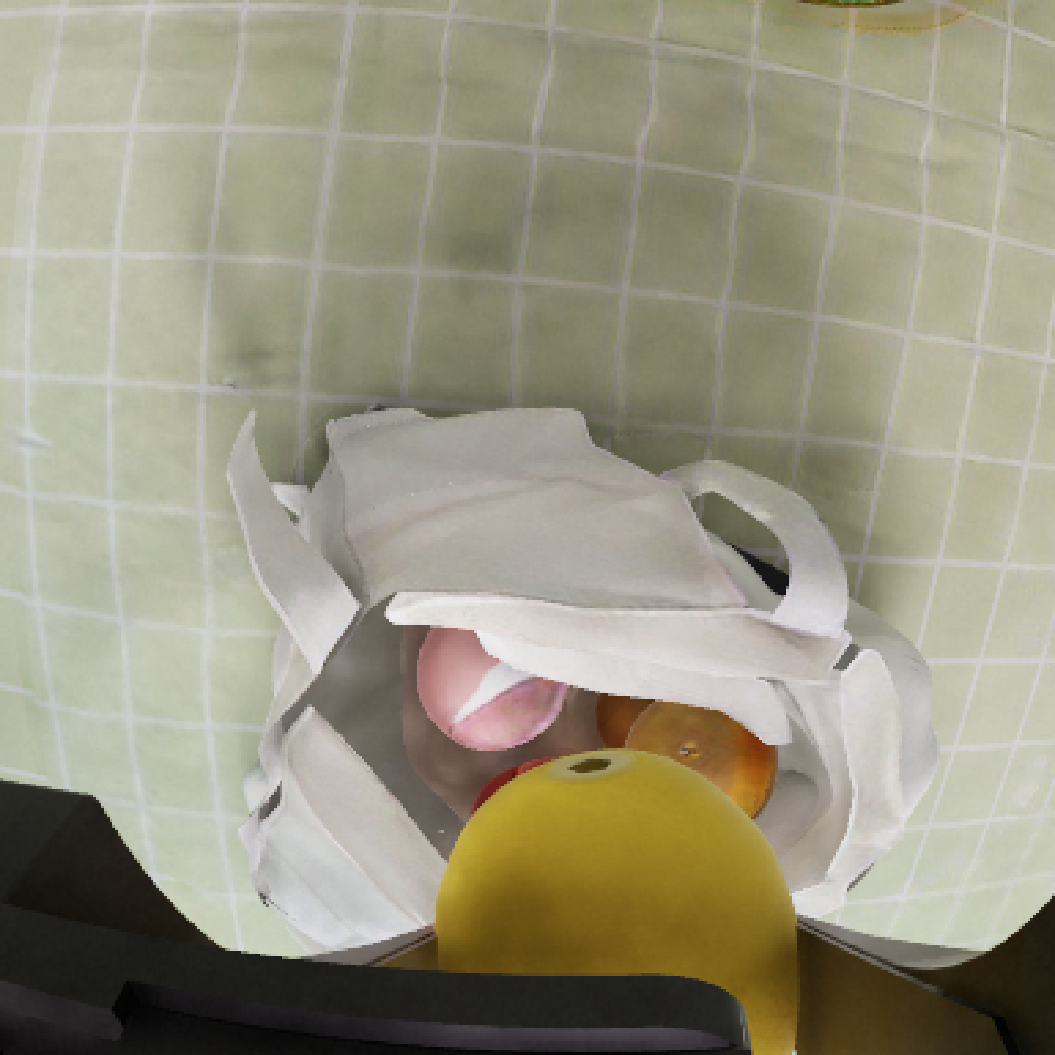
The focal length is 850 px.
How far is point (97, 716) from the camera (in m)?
0.309
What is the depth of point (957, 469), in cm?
32.7
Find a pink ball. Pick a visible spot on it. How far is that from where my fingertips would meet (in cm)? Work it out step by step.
Where the fingertips would meet: at (615, 938), depth ≈ 14.1 cm
Pink ball: at (516, 700), depth ≈ 23.7 cm
Ahead = object depth − fingertip depth = 23.7 − 14.1 = 9.6 cm
Right of the fingertips ≈ -2.7 cm
Down from the fingertips ≈ -2.2 cm
Distance = √(ahead² + right² + down²) = √(9.6² + (-2.7)² + (-2.2)²) = 10.2 cm
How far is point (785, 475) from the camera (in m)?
0.318
